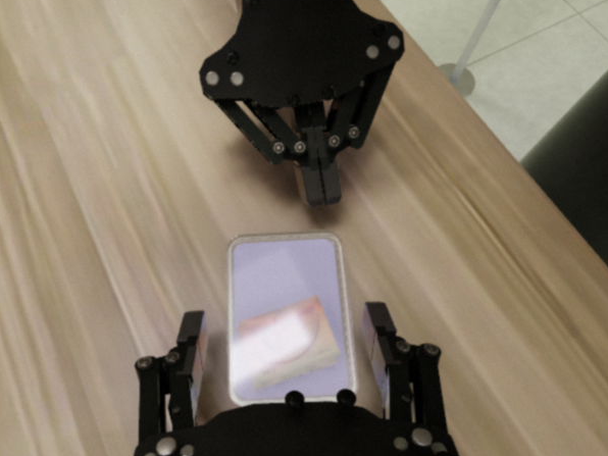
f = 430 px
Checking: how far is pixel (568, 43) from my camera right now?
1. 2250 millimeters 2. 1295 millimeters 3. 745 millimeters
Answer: 2.
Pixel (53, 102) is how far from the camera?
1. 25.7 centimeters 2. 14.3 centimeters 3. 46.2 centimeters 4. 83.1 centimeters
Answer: 1.
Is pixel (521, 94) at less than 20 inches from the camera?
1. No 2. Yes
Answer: 1.
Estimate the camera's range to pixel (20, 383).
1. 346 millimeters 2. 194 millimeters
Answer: 2.
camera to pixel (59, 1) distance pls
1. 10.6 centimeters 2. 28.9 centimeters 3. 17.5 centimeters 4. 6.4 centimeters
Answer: 2.
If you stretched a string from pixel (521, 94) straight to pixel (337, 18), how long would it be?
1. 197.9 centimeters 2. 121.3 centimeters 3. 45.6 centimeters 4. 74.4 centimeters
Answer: 2.
